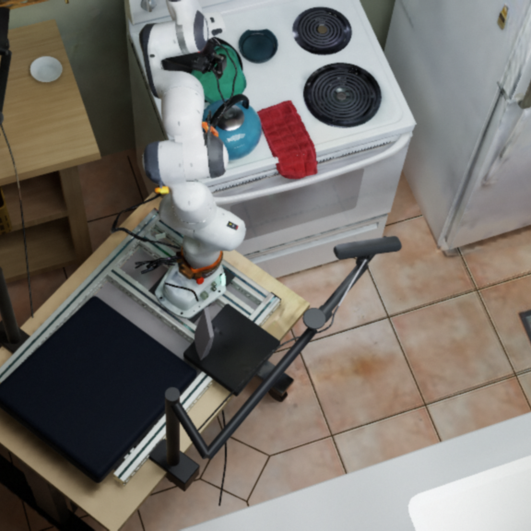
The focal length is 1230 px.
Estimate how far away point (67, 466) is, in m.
3.467
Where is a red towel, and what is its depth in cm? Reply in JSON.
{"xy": [291, 132], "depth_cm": 381.2}
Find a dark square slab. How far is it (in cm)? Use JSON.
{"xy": [88, 363], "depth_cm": 351.7}
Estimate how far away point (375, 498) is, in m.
3.291
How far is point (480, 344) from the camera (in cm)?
454.4
